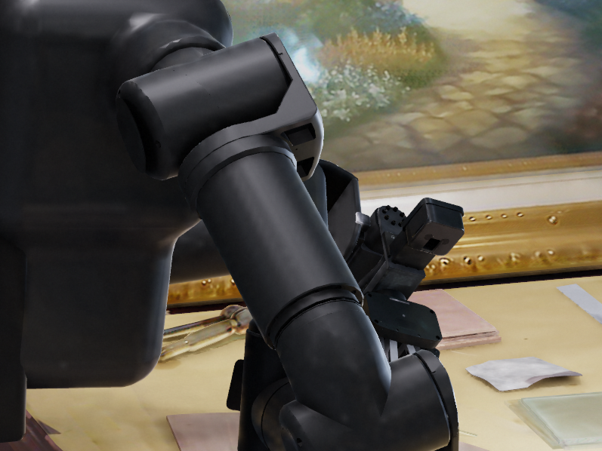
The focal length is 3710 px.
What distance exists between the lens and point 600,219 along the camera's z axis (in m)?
4.196

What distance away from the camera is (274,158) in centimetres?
292.2

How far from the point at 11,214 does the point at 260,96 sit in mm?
252

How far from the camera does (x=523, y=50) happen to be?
4.117 m

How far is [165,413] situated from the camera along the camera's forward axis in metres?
3.729

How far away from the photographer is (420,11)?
4052 mm

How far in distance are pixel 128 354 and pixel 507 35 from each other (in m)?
1.044

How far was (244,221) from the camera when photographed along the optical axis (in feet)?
9.476

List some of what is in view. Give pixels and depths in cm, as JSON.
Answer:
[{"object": "glass cutter", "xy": [196, 337], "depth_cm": 388.7}]

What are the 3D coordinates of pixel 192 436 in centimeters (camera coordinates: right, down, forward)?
(-10.7, 20.9, 366.4)

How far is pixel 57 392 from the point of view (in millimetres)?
3770

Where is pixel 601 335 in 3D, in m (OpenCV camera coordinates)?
(0.325, 0.119, 4.003)

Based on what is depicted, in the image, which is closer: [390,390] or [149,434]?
[390,390]

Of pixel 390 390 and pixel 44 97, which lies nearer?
pixel 390 390

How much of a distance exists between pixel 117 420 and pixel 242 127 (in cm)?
83.7

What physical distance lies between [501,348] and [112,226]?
3.049 feet

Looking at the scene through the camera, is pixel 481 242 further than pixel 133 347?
Yes

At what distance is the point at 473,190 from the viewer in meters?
4.140
